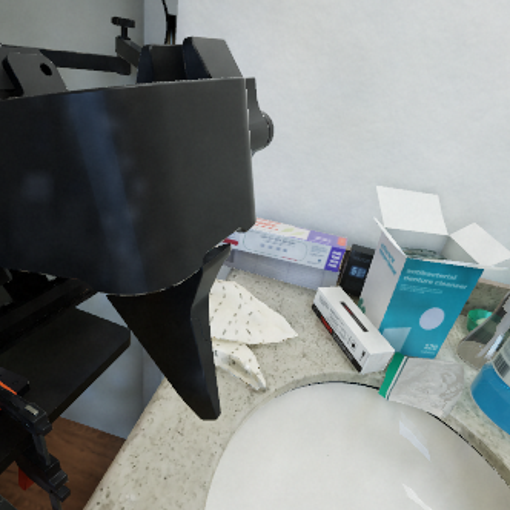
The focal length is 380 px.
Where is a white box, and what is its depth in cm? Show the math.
Position in the image: (349, 326)
Endpoints: (334, 342), (365, 316)
Apparent size = sqrt((365 - 334)^2 + (342 - 316)^2) = 40 px
Real size: about 5.9 cm
Depth = focal length * real size / apparent size = 380 * 5.9 / 40 = 56.0 cm
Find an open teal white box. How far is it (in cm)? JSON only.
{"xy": [432, 289], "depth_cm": 51.1}
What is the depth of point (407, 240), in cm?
58.0
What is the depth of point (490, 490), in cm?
47.7
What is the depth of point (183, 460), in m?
0.389
